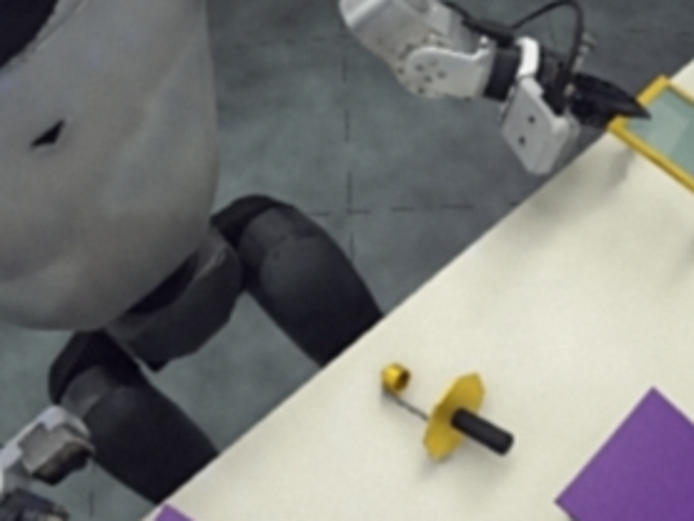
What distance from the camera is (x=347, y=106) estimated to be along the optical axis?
1.628 meters

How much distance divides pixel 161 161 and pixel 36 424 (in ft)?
0.630

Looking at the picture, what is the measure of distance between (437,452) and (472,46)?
313mm

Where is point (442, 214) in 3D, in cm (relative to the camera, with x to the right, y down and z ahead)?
(18.8, -9.3, 148.3)

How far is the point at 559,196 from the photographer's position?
61.4cm

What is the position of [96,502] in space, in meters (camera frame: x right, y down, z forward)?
(-0.457, 0.431, 1.261)

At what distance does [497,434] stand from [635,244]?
22.0 centimetres

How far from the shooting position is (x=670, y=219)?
0.598 m

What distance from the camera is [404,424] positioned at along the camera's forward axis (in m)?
0.534

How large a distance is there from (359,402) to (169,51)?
0.976 feet

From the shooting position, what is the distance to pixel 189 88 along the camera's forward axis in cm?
38.3

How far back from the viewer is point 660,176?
61.8 cm

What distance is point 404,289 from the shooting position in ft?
4.635

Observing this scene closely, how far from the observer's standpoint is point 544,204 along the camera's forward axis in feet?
2.007
